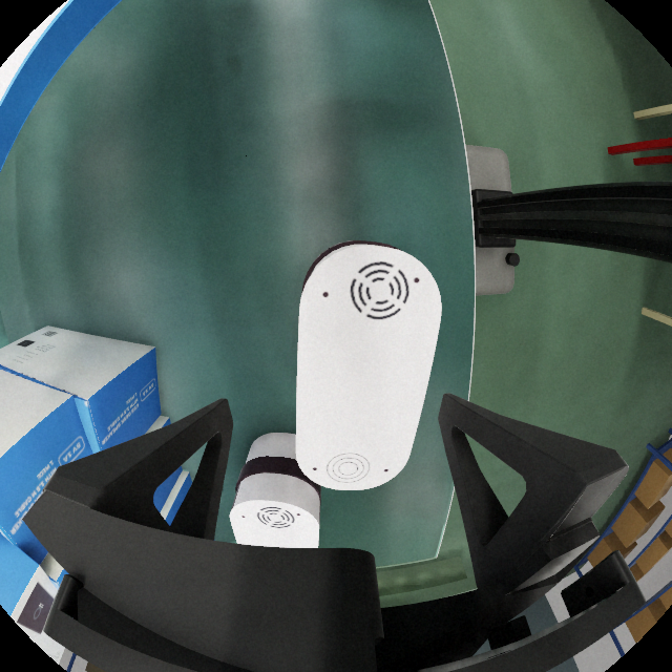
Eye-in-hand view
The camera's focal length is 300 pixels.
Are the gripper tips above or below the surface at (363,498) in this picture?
above
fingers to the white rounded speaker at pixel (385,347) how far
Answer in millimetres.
58
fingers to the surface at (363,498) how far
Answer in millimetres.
270
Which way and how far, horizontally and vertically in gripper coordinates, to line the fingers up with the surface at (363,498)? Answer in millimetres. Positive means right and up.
38, -240
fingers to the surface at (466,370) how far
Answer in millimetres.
201
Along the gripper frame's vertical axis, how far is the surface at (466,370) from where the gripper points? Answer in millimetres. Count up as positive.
-68
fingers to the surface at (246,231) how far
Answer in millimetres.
174
